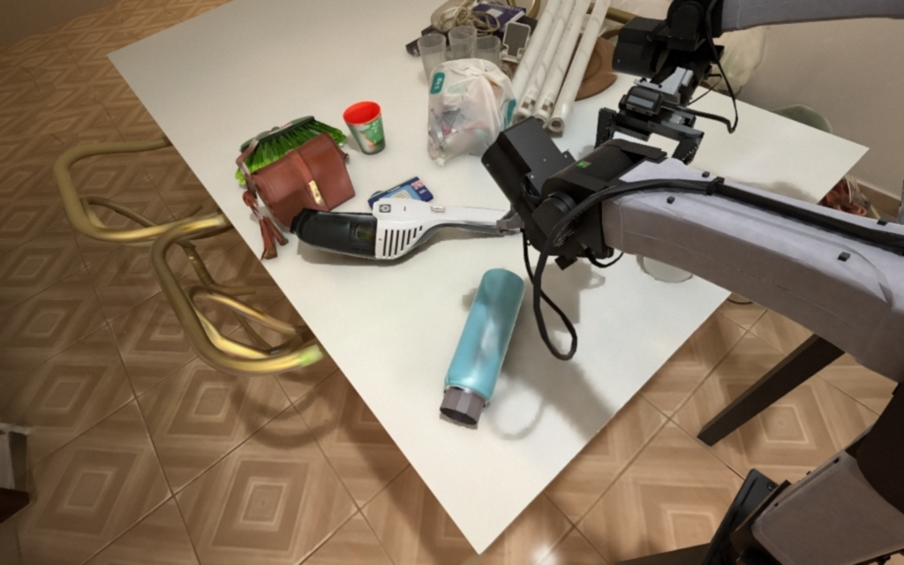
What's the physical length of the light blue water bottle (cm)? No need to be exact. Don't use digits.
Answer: twenty-four centimetres
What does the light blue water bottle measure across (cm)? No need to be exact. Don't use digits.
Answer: seven centimetres
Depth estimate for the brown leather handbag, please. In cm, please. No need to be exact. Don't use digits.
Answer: eighty-seven centimetres
